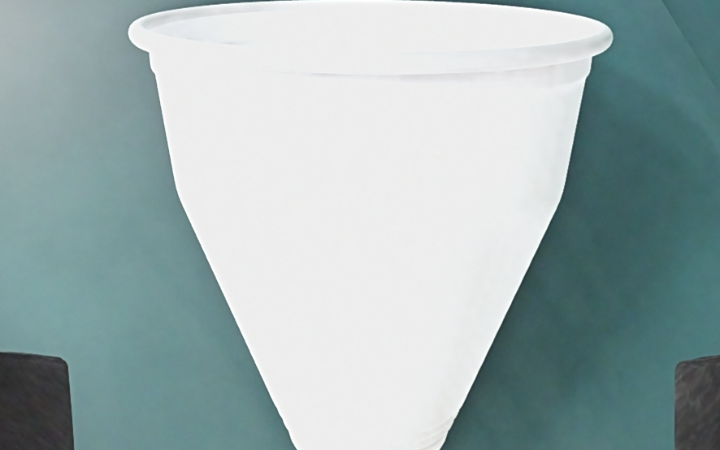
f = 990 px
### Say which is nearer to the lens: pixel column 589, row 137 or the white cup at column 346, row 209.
the white cup at column 346, row 209

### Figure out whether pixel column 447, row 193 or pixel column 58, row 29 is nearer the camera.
pixel column 447, row 193

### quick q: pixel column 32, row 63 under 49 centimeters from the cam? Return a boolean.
true

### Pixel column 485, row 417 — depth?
20.9 centimeters

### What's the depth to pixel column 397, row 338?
15.7 centimeters

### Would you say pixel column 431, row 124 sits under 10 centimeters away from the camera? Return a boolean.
false

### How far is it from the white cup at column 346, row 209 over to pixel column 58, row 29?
9.8 centimeters

